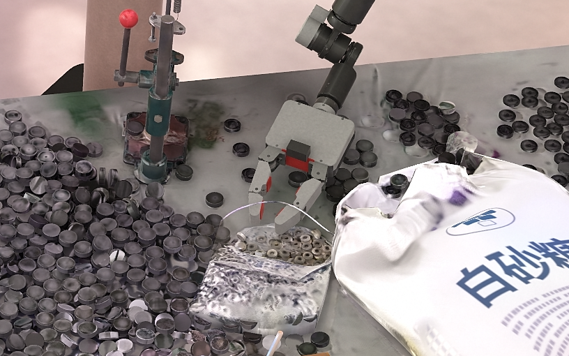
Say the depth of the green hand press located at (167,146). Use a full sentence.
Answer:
The green hand press located at (167,146) has a depth from the camera of 4.67 m.
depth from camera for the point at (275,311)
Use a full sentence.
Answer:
The point at (275,311) is at a depth of 4.34 m.
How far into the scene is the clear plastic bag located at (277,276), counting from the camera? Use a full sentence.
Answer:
Looking through the camera, the clear plastic bag located at (277,276) is about 4.40 m away.
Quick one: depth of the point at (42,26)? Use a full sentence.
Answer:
In this image, the depth of the point at (42,26) is roughly 6.02 m.
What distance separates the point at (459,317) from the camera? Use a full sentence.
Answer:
Seen from the camera, the point at (459,317) lies at a depth of 4.23 m.
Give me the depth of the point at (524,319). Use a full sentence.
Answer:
The camera depth at the point at (524,319) is 4.19 m.
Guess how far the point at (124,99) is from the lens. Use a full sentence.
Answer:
The camera is separated from the point at (124,99) by 4.78 m.
